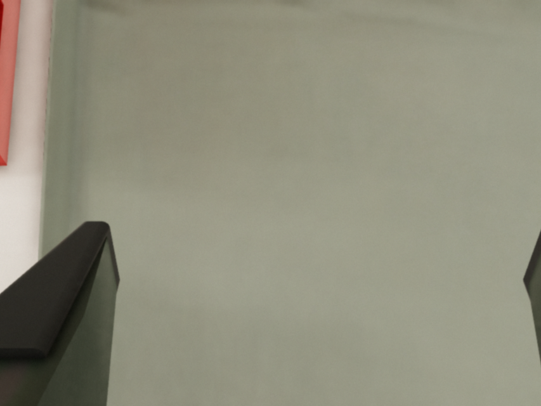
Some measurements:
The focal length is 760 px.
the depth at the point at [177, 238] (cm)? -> 31.2 cm
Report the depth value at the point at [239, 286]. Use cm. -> 30.6 cm
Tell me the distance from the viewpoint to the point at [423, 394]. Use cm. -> 29.3 cm
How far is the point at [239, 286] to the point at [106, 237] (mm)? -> 211 mm
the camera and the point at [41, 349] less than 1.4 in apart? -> no
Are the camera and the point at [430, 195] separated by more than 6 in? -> yes
